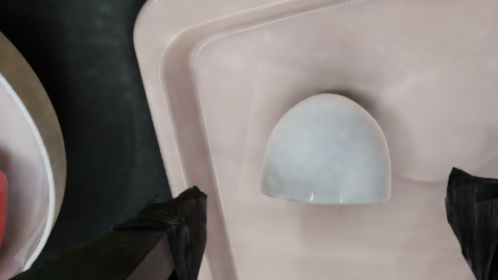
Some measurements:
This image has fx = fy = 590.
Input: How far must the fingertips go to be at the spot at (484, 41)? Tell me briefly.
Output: Approximately 71mm.
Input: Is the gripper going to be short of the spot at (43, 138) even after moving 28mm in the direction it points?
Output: no
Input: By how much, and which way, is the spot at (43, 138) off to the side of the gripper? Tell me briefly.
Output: Estimate: 73mm to the left.
